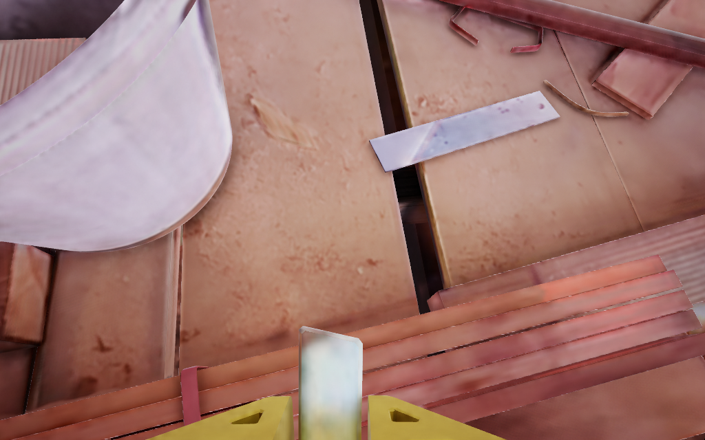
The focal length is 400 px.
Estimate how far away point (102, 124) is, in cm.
17.9
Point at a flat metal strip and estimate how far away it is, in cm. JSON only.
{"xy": [390, 152], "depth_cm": 38.1}
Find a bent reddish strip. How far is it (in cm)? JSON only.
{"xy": [540, 38], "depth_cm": 44.6}
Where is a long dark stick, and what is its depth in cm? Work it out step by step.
Pixel: (676, 46)
Edges: (571, 34), (578, 6)
Size in the image = √((578 − 571)² + (34 − 6)²) = 29 px
Physical size ≈ 3.1 cm
Distance = focal length × physical size / size in the image = 400 × 3.1 / 29 = 42.8 cm
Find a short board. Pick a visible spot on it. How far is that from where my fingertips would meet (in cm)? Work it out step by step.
Where the fingertips would meet: pixel (330, 412), depth ≈ 8.3 cm
Short board: pixel (634, 71), depth ≈ 43.4 cm
Forward = object depth − fingertip depth = 43.4 − 8.3 = 35.1 cm
Right of the fingertips ≈ 31.3 cm
Down from the fingertips ≈ -20.3 cm
Total distance = √(forward² + right² + down²) = √(35.1² + 31.3² + (-20.3)²) = 51.2 cm
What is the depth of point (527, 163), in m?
0.39
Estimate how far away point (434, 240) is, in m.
0.37
